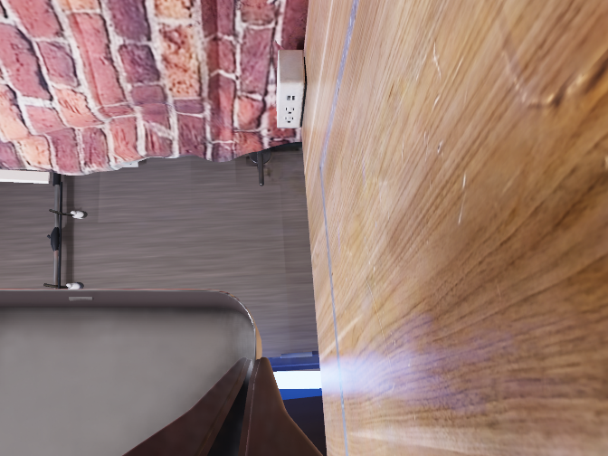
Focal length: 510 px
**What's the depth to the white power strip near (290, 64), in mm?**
Its depth is about 860 mm.

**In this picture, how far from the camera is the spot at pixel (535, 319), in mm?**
The depth is 177 mm.

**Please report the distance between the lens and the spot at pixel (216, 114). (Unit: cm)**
Maybe 106.2 cm.

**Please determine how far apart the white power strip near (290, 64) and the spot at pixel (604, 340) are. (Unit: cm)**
Best guess: 78.8 cm.

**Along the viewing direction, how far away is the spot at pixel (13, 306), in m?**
I'd say 0.139 m.

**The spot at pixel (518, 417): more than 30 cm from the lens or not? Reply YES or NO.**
NO

